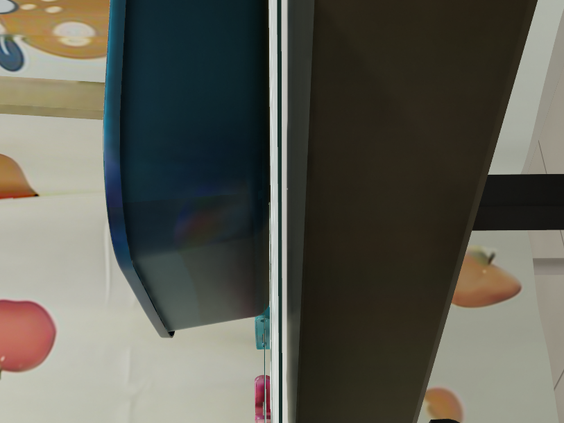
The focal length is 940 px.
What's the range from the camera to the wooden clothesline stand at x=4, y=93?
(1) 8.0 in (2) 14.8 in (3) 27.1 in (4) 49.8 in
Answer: (3)
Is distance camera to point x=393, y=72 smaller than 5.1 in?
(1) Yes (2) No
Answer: (1)
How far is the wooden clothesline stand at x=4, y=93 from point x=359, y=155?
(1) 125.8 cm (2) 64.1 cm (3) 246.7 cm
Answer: (2)
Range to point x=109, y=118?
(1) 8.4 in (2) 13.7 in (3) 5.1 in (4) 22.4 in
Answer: (2)
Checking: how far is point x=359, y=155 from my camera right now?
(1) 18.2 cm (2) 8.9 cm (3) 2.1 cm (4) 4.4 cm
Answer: (2)
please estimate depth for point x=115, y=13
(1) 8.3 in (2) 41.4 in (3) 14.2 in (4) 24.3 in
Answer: (3)
